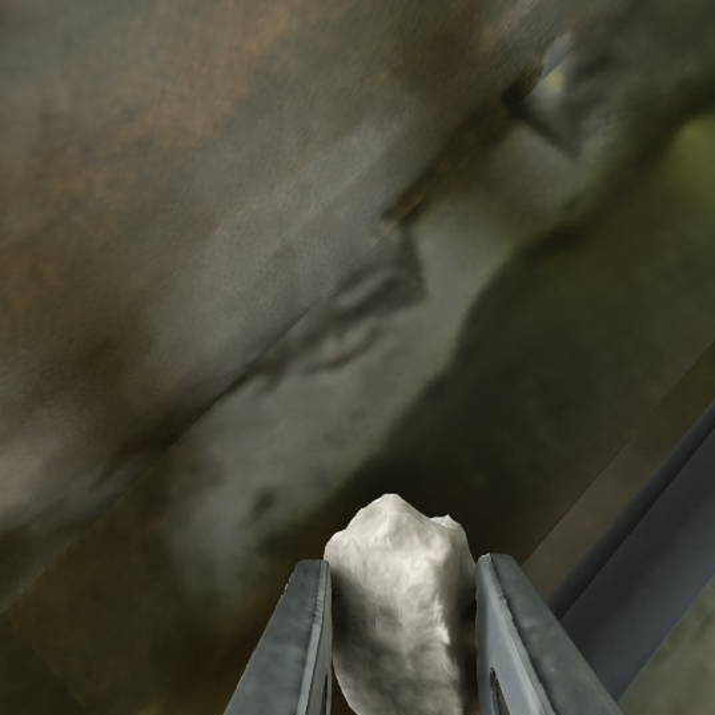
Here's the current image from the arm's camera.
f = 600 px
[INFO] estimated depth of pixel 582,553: 0.286 meters.
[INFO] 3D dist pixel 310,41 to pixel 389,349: 0.178 meters.
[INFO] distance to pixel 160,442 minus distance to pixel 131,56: 0.177 meters.
